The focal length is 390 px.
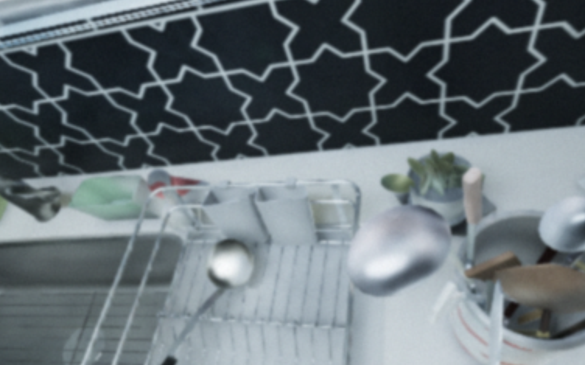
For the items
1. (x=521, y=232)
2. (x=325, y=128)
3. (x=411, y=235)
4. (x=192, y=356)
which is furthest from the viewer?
(x=325, y=128)

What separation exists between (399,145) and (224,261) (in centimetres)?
37.0

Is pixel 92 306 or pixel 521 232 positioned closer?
pixel 521 232

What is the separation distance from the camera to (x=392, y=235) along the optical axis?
0.274 m

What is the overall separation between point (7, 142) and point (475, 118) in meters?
0.894

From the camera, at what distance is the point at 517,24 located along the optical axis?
498 millimetres

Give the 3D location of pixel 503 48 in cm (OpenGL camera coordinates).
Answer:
(28.6, 17.8, -52.9)

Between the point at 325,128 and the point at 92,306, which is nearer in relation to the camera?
the point at 325,128

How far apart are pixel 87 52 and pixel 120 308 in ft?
1.999

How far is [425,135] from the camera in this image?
26.88 inches

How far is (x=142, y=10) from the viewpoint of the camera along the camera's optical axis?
543mm

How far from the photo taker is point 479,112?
2.051ft

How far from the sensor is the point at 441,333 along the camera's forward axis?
50.8 cm

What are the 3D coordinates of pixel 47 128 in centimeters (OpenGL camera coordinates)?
(-45.7, 9.7, -77.0)

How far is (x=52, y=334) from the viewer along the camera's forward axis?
95.4 cm

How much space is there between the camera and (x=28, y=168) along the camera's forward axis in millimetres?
903

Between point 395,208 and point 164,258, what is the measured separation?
0.656 m
